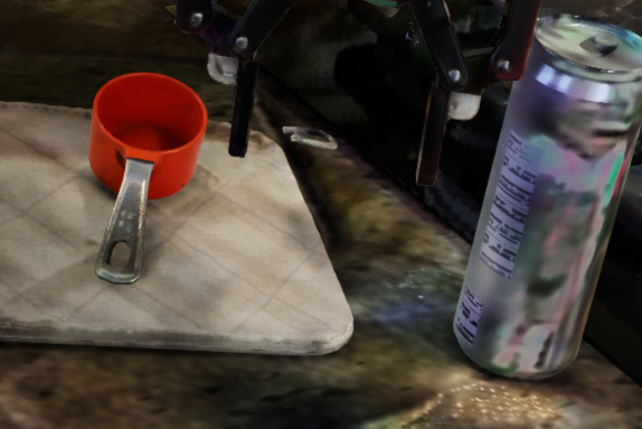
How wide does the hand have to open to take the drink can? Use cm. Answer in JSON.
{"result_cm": 5.7}
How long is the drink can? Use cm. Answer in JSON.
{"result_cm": 16.1}
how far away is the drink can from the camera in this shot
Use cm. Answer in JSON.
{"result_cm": 103.0}
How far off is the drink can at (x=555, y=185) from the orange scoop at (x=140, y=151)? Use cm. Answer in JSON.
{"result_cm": 19.9}
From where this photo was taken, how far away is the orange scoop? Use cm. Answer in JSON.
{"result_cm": 110.6}
